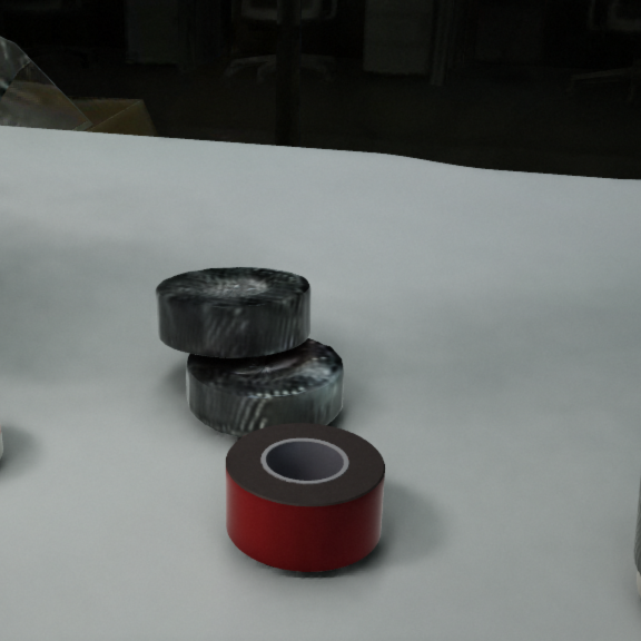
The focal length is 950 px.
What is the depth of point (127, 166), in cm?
80.1
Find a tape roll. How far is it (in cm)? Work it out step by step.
Position in the image: (309, 483)
Edges: (225, 497), (382, 497)
Span in the image = 382 − 225 = 157 px
Physical span ≈ 5.1 cm
Distance from the camera = focal length × physical span / span in the image = 950 × 5.1 / 157 = 30.9 cm
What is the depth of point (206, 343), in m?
0.39
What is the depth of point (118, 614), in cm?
28.8
